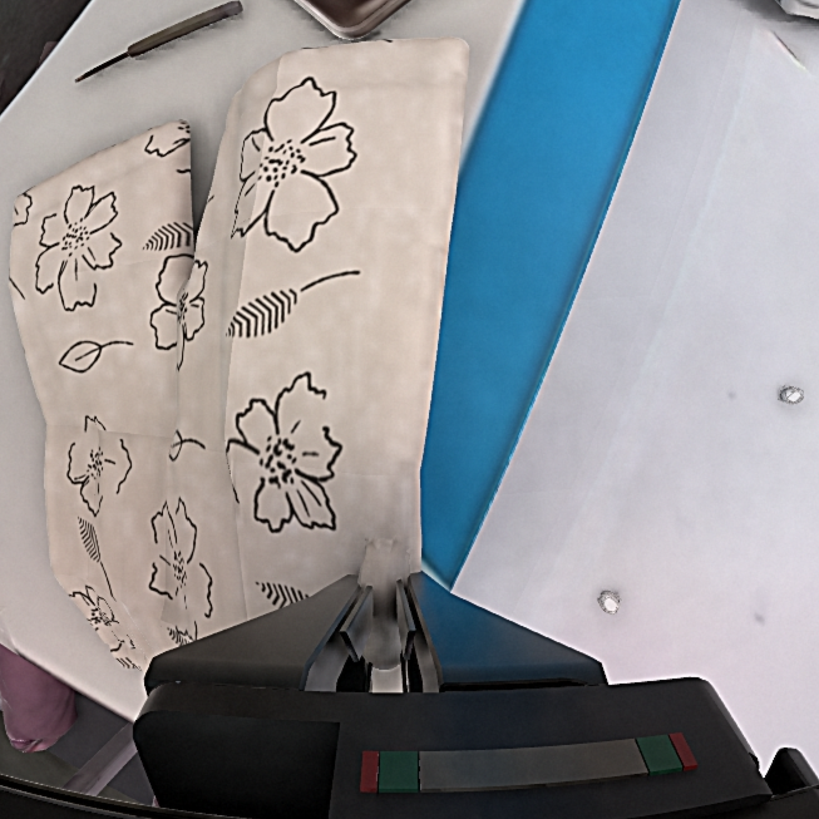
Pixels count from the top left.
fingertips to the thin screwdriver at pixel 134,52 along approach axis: 3.8 inches
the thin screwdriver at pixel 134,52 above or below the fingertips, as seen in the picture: Above
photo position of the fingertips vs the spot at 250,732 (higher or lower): Higher
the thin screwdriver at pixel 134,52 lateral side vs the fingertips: Left
